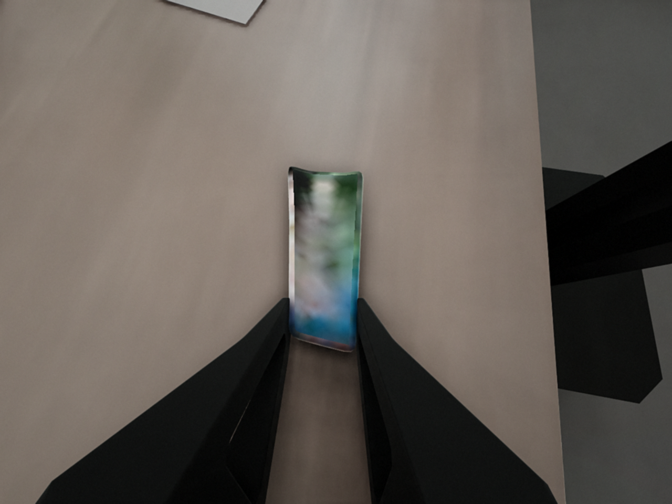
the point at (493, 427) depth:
10.8 cm.
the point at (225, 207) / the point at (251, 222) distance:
1.8 cm.
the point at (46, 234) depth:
13.6 cm.
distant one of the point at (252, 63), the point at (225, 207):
The point at (252, 63).
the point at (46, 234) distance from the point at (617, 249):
66.0 cm.
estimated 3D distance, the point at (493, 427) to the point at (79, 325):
20.2 cm.
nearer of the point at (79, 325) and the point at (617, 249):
The point at (79, 325).
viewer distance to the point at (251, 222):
13.7 cm.
